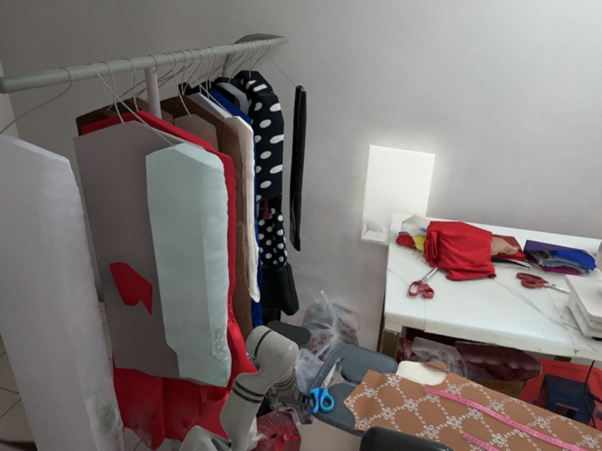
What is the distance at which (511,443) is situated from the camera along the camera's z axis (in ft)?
3.419

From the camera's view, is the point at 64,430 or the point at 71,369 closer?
the point at 71,369

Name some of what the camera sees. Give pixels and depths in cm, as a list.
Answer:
- mint garment [203, 194]: 86.2 cm
- blue handled scissors [320, 396]: 113.5 cm
- brown patterned fabric [432, 413]: 110.1 cm
- beige cloth [499, 246]: 164.5 cm

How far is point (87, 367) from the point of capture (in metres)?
1.108

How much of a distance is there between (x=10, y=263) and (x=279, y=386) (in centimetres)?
66.4

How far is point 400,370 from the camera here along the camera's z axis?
1228 mm

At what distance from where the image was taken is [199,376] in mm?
1103

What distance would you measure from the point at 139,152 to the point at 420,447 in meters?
0.765

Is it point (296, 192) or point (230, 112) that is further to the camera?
point (296, 192)

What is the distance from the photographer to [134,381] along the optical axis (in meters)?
1.253

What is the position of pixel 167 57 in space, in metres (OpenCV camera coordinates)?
(-0.320, -0.405, 1.074)

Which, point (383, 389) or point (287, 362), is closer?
point (287, 362)

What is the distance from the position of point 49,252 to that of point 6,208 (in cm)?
12.3

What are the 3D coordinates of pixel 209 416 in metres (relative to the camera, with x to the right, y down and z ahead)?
(-0.262, 0.547, 1.280)

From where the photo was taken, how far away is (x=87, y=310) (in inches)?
41.32

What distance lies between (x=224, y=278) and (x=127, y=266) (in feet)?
0.902

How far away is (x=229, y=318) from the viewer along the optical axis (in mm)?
1088

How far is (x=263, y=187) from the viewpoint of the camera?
1645mm
